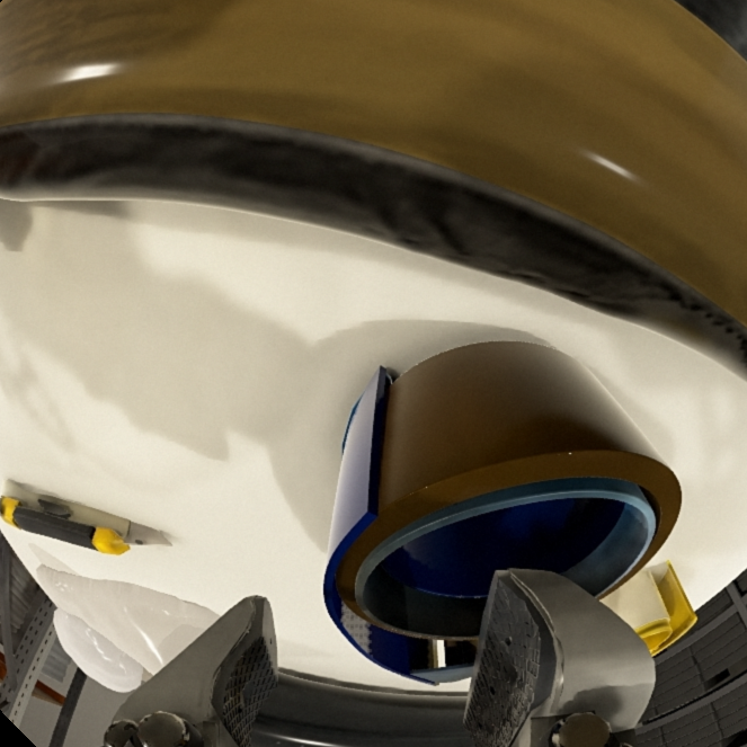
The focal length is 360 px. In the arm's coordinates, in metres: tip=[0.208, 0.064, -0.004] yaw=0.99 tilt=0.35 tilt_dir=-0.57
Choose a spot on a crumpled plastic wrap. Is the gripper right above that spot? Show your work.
Crumpled plastic wrap: pixel (150, 633)
Spot straight below the gripper: (379, 538)
Error right in the image ≈ -0.175 m
Error up in the image ≈ -0.169 m
Image right, in the arm's axes = (cos(yaw), sin(yaw)) = (cos(0.99), sin(0.99)) = (0.549, 0.836)
Image up, in the arm's axes = (-sin(yaw), cos(yaw)) = (-0.836, 0.549)
Move = error right × image right + error up × image up = -0.175 × (0.549, 0.836) + (-0.169) × (-0.836, 0.549) = (0.045, -0.239) m
New position = tip + move = (0.208, 0.064) + (0.045, -0.239) = (0.253, -0.175) m
Distance to move = √(0.045² + (-0.239)²) = 0.243 m
Lined up (within 0.02 m)? 0.243 ≥ 0.02, so no
